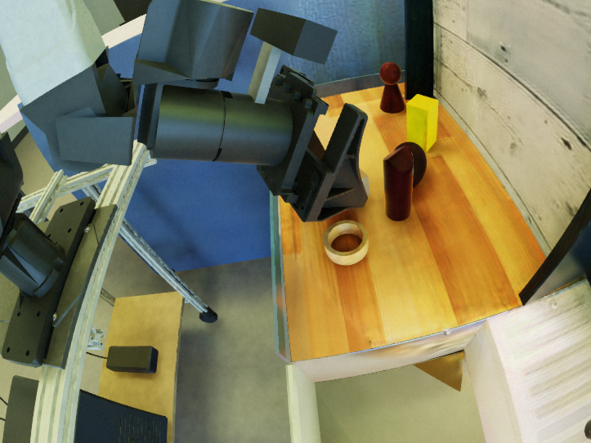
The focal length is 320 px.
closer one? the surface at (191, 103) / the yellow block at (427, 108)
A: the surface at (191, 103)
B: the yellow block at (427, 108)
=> A
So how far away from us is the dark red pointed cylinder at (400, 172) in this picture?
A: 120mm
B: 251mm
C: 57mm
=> B
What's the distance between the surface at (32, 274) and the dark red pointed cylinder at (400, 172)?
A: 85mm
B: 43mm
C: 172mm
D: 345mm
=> D
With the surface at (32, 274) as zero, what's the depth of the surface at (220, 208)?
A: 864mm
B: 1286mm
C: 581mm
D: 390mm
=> C
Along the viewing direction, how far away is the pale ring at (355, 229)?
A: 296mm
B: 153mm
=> A
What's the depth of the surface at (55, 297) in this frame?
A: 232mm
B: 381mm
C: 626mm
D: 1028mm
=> A
